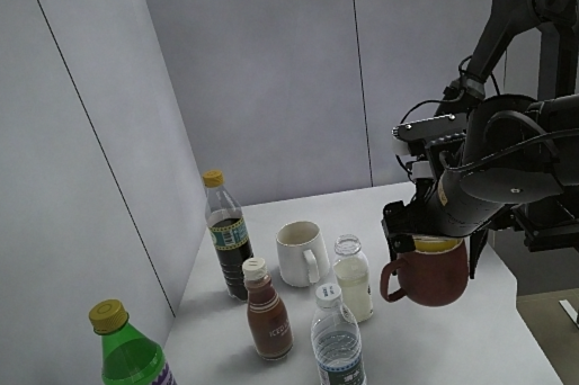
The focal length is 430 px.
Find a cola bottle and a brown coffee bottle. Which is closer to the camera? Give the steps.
Cola bottle: at (220, 206), depth ≈ 68.0 cm
Brown coffee bottle: at (260, 292), depth ≈ 58.8 cm
Compare the depths: 58.8 < 68.0
Closer to the camera: brown coffee bottle
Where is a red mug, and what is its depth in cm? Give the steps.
Position in the image: (446, 281)
Opposite edges: (379, 289), (468, 268)
Apparent span = √((468 − 379)² + (289 − 268)²) = 91 px
Actual span ≈ 11.3 cm
Depth = focal length × actual span ÷ apparent span = 430 × 11.3 ÷ 91 = 53.4 cm
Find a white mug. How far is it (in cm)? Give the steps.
Position in the image: (309, 251)
Opposite edges: (293, 221), (309, 285)
Apparent span = √((309 − 293)² + (285 − 221)²) = 66 px
Actual span ≈ 12.3 cm
Depth = focal length × actual span ÷ apparent span = 430 × 12.3 ÷ 66 = 80.1 cm
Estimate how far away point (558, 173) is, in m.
0.27
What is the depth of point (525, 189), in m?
0.28
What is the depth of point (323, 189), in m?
1.12
